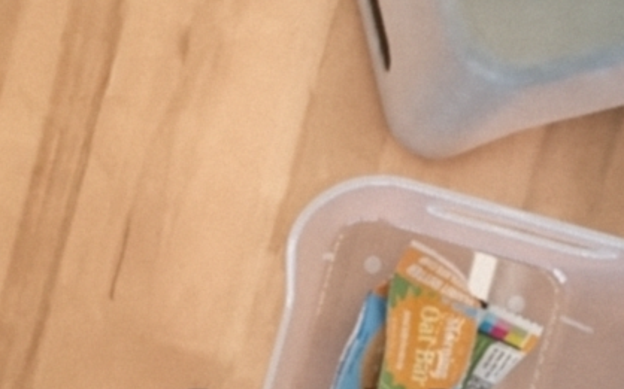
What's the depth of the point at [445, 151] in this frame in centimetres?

17 centimetres.

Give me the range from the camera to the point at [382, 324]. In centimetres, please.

15 centimetres.

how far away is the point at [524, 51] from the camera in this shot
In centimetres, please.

10 centimetres.

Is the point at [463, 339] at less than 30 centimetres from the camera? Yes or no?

Yes.

